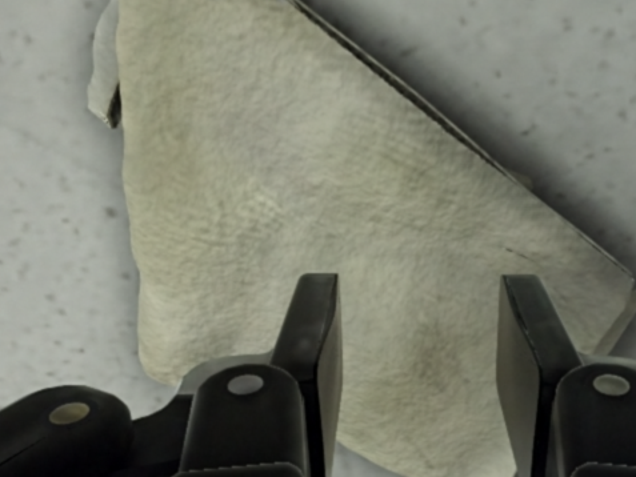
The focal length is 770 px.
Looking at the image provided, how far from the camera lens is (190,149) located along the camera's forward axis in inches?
6.84

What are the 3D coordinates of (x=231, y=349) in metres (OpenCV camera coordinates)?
(-0.022, 0.029, 0.202)

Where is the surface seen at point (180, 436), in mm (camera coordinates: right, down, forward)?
(-15, 23, 90)

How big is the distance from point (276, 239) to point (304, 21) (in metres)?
0.050

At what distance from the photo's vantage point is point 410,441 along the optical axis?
0.673ft

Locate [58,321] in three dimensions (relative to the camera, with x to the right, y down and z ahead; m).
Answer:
(-0.070, 0.023, 0.219)

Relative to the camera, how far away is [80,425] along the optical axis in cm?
8.4

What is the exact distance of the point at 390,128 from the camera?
162 mm

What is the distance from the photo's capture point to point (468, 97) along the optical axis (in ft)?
0.613

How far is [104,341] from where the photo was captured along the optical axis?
219 millimetres

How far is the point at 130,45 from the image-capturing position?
16.6cm

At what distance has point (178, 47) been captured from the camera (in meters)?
0.163

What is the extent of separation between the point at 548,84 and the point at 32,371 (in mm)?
160

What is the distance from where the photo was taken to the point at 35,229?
0.692 ft
